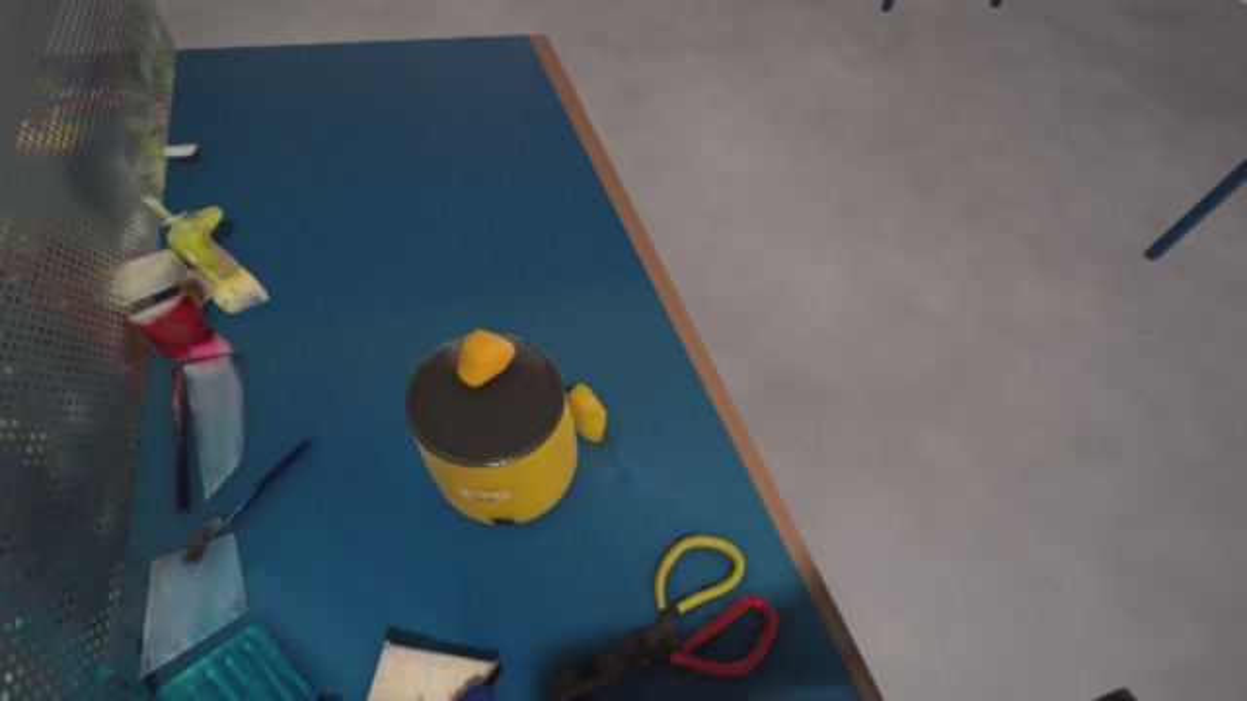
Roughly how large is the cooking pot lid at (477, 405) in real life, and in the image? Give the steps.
Actual span ≈ 12.6 cm
Edges: (436, 447), (533, 350)
Span in the image = √((533 - 436)² + (447 - 350)²) = 137 px
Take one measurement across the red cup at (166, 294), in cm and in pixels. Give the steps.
Actual span ≈ 11.8 cm
Edges: (153, 253), (186, 357)
Span in the image = √((186 - 153)² + (357 - 253)²) = 109 px
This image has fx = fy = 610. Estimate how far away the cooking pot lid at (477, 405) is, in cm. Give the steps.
Distance = focal length · actual span / span in the image = 610 · 12.6 / 137 = 56.1 cm
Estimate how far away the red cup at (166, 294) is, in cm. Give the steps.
Distance = focal length · actual span / span in the image = 610 · 11.8 / 109 = 66.0 cm
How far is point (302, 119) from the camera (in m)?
0.952
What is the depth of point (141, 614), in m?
0.529
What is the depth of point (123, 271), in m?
0.647
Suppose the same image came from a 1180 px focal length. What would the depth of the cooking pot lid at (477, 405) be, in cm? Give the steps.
Distance = focal length · actual span / span in the image = 1180 · 12.6 / 137 = 108.5 cm
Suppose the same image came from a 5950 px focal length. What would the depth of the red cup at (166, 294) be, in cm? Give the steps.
Distance = focal length · actual span / span in the image = 5950 · 11.8 / 109 = 644.1 cm
